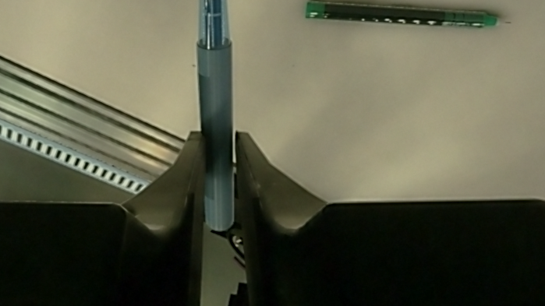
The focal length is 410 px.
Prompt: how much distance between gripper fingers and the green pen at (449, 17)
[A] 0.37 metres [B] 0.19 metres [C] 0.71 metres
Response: B

